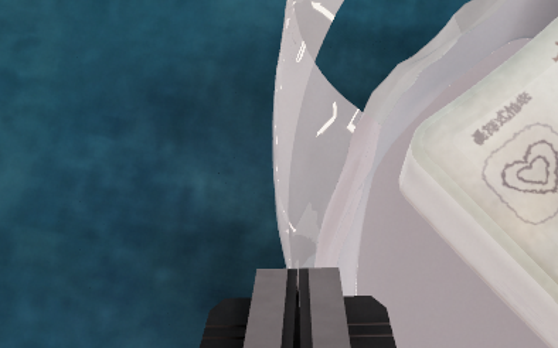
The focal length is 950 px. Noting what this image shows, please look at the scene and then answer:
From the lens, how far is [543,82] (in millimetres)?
363

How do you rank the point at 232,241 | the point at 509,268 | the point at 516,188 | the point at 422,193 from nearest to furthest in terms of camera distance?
the point at 516,188 → the point at 509,268 → the point at 422,193 → the point at 232,241

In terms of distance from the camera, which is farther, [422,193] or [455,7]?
[455,7]

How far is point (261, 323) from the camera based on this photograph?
13.4 centimetres

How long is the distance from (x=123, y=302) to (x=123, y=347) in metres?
0.03

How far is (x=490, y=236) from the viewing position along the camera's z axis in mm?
374

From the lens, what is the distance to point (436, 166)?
368mm

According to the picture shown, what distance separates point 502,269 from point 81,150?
0.25 meters

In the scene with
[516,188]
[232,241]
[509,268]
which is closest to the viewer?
[516,188]

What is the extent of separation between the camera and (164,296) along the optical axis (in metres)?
0.53

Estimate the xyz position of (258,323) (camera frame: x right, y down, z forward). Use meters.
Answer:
(-0.003, 0.021, 0.134)

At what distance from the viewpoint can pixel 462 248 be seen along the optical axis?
1.571ft

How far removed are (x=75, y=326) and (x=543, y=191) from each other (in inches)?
11.24

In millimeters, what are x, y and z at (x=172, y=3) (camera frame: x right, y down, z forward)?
(-62, -98, 546)

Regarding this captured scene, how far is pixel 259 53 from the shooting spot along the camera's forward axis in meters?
0.54

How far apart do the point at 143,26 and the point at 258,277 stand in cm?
41.5

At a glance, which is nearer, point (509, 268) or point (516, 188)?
point (516, 188)

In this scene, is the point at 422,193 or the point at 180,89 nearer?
the point at 422,193

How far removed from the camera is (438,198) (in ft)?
1.35

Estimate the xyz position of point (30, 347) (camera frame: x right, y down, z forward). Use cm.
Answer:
(-13.8, 9.6, 53.3)

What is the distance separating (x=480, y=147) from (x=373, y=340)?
0.778ft

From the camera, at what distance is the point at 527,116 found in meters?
0.36
